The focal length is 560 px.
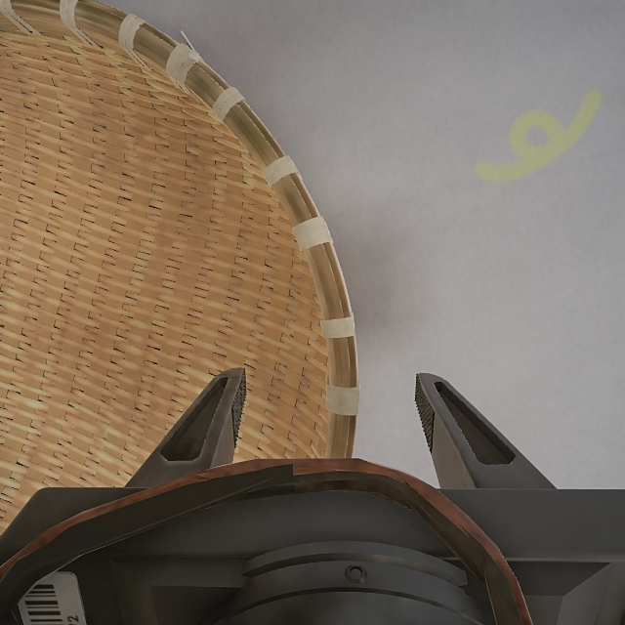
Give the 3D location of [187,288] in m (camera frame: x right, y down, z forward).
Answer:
(-0.059, -0.011, 0.265)

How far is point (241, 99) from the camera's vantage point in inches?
7.20

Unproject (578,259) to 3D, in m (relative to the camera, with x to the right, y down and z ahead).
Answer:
(0.112, -0.022, 0.234)

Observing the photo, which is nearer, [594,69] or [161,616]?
[161,616]

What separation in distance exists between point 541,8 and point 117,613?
25.7 centimetres

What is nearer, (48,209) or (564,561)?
(564,561)

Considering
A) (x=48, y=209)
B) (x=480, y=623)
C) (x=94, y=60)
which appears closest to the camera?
(x=480, y=623)

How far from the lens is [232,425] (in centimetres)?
15.3

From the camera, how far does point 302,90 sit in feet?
0.825

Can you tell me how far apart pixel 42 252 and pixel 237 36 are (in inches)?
5.52

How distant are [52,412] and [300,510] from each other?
9.14 inches

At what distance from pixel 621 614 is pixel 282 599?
0.174ft

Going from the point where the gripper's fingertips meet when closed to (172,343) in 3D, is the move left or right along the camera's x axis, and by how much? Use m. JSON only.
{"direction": "left", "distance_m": 0.073}

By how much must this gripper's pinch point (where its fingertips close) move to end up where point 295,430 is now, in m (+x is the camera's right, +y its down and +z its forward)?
(-0.013, 0.028, 0.065)

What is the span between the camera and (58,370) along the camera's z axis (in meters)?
0.279

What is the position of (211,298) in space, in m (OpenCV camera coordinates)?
(-0.048, -0.007, 0.263)

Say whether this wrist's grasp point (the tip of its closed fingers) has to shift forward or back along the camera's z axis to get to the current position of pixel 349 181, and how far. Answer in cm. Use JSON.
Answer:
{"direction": "forward", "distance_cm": 7.5}

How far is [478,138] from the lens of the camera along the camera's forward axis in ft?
0.784

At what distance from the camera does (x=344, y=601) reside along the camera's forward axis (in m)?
0.070

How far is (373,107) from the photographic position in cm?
24.6

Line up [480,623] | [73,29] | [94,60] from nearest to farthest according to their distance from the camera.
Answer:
[480,623]
[73,29]
[94,60]

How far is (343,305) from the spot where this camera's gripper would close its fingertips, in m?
0.026

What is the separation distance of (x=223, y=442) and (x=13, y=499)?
19.9 centimetres

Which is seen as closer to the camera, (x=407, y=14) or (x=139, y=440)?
(x=407, y=14)

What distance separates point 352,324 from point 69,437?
17.8 centimetres

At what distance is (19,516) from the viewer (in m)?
0.089

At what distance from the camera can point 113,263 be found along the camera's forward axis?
0.271 metres
